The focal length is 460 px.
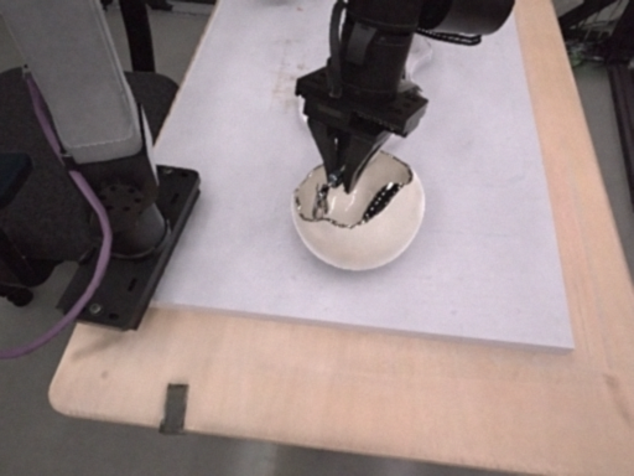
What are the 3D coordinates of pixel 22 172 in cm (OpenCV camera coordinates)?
(-34.5, -7.6, 54.0)

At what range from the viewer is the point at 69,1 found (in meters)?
0.270

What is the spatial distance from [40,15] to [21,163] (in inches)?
12.99

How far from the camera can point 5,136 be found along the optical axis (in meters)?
0.928

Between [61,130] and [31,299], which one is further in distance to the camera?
[31,299]

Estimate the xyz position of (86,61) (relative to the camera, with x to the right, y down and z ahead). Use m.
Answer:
(-0.151, -0.115, 0.301)

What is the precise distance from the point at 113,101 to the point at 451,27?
0.263 meters

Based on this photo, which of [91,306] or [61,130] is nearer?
[61,130]

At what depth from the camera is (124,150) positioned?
35.7 cm

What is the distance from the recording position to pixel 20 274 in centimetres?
78.7

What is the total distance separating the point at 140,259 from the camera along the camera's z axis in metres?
0.464

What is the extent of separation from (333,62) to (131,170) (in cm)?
18.1

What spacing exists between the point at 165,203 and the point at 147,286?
3.99 inches

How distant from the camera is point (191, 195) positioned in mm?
519

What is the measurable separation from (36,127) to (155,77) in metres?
0.263

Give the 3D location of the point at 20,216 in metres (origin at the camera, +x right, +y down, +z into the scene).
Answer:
(-0.525, -0.038, 0.815)

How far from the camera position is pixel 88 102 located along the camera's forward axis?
32.3cm

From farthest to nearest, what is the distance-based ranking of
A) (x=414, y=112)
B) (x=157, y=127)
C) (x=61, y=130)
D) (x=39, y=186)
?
(x=157, y=127), (x=39, y=186), (x=414, y=112), (x=61, y=130)

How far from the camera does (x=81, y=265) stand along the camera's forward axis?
18.81 inches

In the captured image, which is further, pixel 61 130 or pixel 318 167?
pixel 318 167

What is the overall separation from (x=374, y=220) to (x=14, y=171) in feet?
1.389

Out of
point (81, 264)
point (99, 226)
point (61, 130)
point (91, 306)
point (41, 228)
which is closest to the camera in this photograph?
point (61, 130)

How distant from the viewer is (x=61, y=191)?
842 mm
